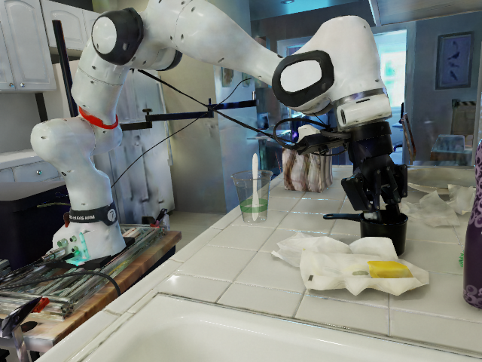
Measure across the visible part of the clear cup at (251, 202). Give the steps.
True span: about 13.2 cm
Endpoints: (251, 169), (251, 225)
Span in the image = 225 - 169 = 56 px
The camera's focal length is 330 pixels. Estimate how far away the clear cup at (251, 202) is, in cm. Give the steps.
Distance = focal length * true span / span in the image = 330 * 13.2 / 56 = 77.8 cm
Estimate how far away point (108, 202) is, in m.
0.938
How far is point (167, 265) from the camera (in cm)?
58.4
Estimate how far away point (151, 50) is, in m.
0.717
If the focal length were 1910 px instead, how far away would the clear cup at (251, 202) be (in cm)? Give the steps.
Distance = focal length * true span / span in the image = 1910 * 13.2 / 56 = 450.2 cm
